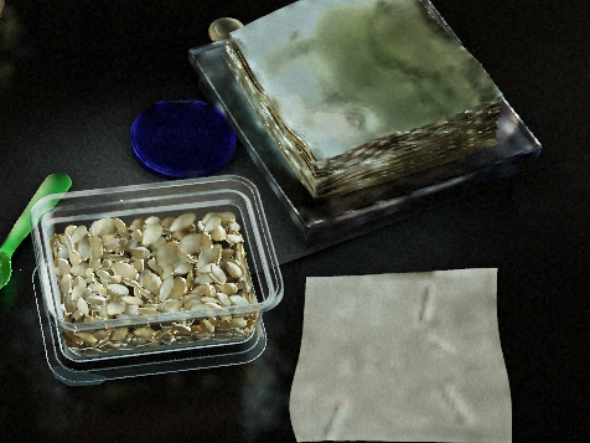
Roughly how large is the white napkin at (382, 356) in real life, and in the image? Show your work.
True size ≈ 15.9 cm
Opposite edges: (298, 356), (503, 356)
Apparent size = 503 - 298 = 205 px
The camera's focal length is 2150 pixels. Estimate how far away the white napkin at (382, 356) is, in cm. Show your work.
Depth = focal length · true size / apparent size = 2150 · 15.9 / 205 = 166.8 cm
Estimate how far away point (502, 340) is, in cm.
169.0
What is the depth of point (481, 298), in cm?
171.3
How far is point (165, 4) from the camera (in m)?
1.937
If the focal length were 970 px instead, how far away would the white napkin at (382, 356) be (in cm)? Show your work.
Depth = focal length · true size / apparent size = 970 · 15.9 / 205 = 75.2 cm
